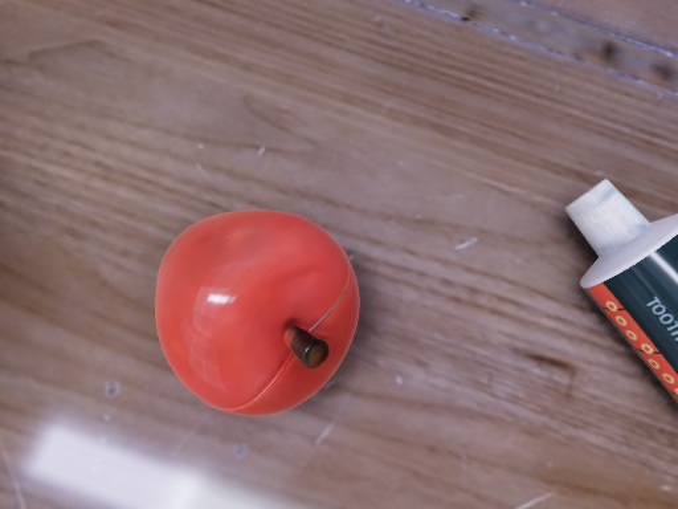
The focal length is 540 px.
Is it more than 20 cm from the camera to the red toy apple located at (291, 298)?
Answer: No
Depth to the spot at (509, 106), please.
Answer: 21.6 cm
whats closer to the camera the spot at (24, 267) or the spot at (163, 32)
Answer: The spot at (24, 267)
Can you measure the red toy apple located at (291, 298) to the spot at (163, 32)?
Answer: 13.9 cm
